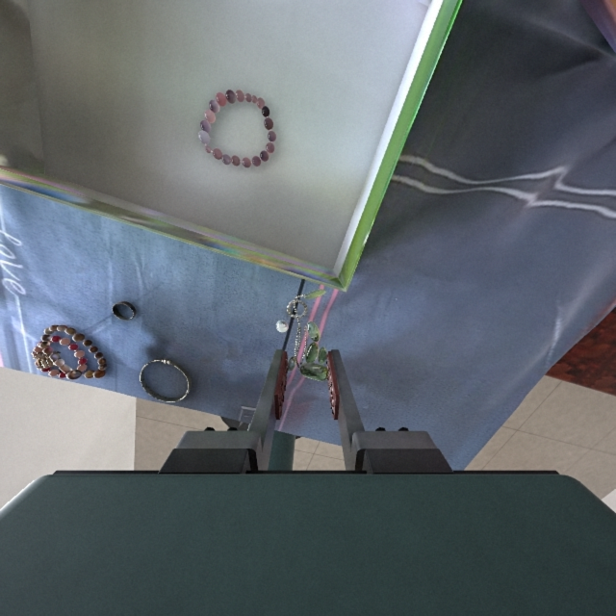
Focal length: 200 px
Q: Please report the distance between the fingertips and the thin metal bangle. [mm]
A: 237 mm.
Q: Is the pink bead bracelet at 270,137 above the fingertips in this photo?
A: Yes.
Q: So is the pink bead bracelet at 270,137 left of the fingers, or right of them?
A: Left.
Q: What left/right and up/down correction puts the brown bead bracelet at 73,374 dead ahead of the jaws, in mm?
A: 272 mm left; 72 mm down.
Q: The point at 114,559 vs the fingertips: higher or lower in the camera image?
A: Lower.
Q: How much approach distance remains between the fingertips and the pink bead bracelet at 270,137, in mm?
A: 84 mm.
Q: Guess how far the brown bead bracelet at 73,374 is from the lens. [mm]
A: 234 mm.
